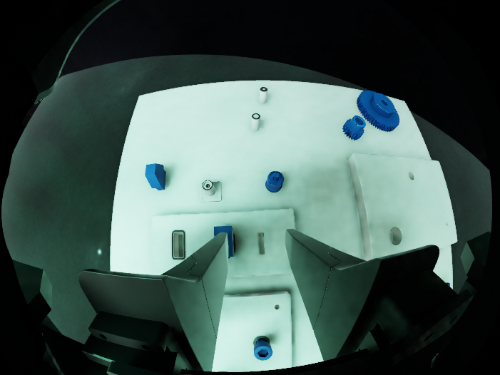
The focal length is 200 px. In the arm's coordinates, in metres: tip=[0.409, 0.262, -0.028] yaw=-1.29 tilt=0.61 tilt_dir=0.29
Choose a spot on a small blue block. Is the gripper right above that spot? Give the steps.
Small blue block: pixel (155, 171)
Where the gripper would land: (254, 243)
Error right in the picture ≈ -0.075 m
Error up in the picture ≈ 0.057 m
Picture right, in the arm's axes = (cos(yaw), sin(yaw)) = (cos(-1.29), sin(-1.29)) = (0.277, -0.961)
Picture up, in the arm's axes = (-sin(yaw), cos(yaw)) = (0.961, 0.277)
Move = error right × picture right + error up × picture up = -0.075 × (0.277, -0.961) + 0.057 × (0.961, 0.277) = (0.034, 0.088) m
Goal = tip + move = (0.409, 0.262) + (0.034, 0.088) = (0.443, 0.350) m
Distance to move = √(0.034² + 0.088²) = 0.094 m
Lined up (within 0.02 m)? 0.094 ≥ 0.02, so no
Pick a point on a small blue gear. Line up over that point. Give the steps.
Small blue gear: pixel (358, 125)
Where the gripper would land: (254, 243)
Error right in the picture ≈ 0.110 m
Error up in the picture ≈ 0.103 m
Picture right, in the arm's axes = (cos(yaw), sin(yaw)) = (cos(-1.29), sin(-1.29)) = (0.277, -0.961)
Picture up, in the arm's axes = (-sin(yaw), cos(yaw)) = (0.961, 0.277)
Move = error right × picture right + error up × picture up = 0.110 × (0.277, -0.961) + 0.103 × (0.961, 0.277) = (0.129, -0.077) m
Goal = tip + move = (0.409, 0.262) + (0.129, -0.077) = (0.538, 0.185) m
Distance to move = √(0.129² + (-0.077)²) = 0.150 m
Lined up already (within 0.02 m)? 0.150 ≥ 0.02, so no
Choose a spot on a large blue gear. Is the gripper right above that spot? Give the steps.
Large blue gear: pixel (382, 120)
Where the gripper would land: (254, 243)
Error right in the picture ≈ 0.161 m
Error up in the picture ≈ 0.124 m
Picture right, in the arm's axes = (cos(yaw), sin(yaw)) = (cos(-1.29), sin(-1.29)) = (0.277, -0.961)
Picture up, in the arm's axes = (-sin(yaw), cos(yaw)) = (0.961, 0.277)
Move = error right × picture right + error up × picture up = 0.161 × (0.277, -0.961) + 0.124 × (0.961, 0.277) = (0.164, -0.120) m
Goal = tip + move = (0.409, 0.262) + (0.164, -0.120) = (0.573, 0.142) m
Distance to move = √(0.164² + (-0.120)²) = 0.203 m
Lined up (within 0.02 m)? 0.203 ≥ 0.02, so no
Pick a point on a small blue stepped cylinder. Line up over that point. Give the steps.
Small blue stepped cylinder: pixel (275, 184)
Where the gripper would land: (254, 243)
Error right in the picture ≈ 0.019 m
Error up in the picture ≈ 0.044 m
Picture right, in the arm's axes = (cos(yaw), sin(yaw)) = (cos(-1.29), sin(-1.29)) = (0.277, -0.961)
Picture up, in the arm's axes = (-sin(yaw), cos(yaw)) = (0.961, 0.277)
Move = error right × picture right + error up × picture up = 0.019 × (0.277, -0.961) + 0.044 × (0.961, 0.277) = (0.048, -0.006) m
Goal = tip + move = (0.409, 0.262) + (0.048, -0.006) = (0.457, 0.256) m
Distance to move = √(0.048² + (-0.006)²) = 0.048 m
Lined up already (within 0.02 m)? 0.048 ≥ 0.02, so no
